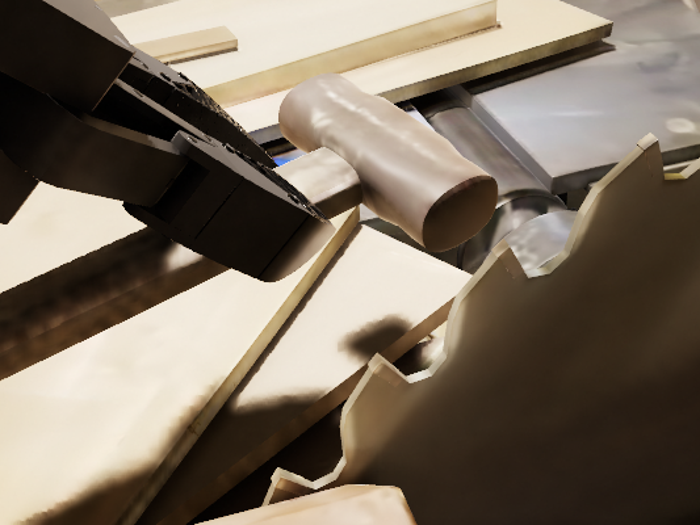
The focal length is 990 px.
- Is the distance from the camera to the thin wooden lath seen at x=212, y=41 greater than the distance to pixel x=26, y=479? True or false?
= True.
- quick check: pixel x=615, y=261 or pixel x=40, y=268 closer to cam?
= pixel x=615, y=261
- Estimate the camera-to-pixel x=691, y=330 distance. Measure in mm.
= 276
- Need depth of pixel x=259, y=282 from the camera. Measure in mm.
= 463
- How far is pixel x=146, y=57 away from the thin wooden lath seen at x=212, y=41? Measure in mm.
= 358
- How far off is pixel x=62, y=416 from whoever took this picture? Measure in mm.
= 397
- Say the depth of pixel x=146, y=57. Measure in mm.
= 326
